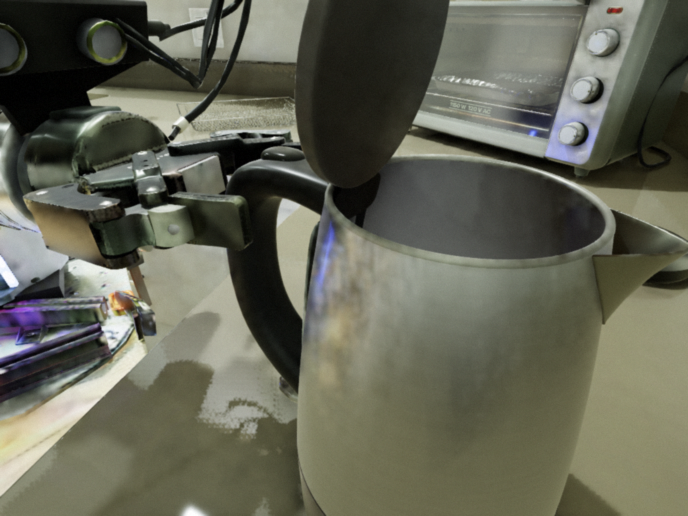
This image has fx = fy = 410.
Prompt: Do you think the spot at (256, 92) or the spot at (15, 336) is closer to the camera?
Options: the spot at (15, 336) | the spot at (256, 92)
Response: the spot at (15, 336)

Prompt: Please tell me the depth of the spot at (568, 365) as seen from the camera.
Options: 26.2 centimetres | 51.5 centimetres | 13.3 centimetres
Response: 13.3 centimetres

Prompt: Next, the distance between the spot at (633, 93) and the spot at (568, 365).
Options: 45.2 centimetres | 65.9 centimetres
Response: 65.9 centimetres

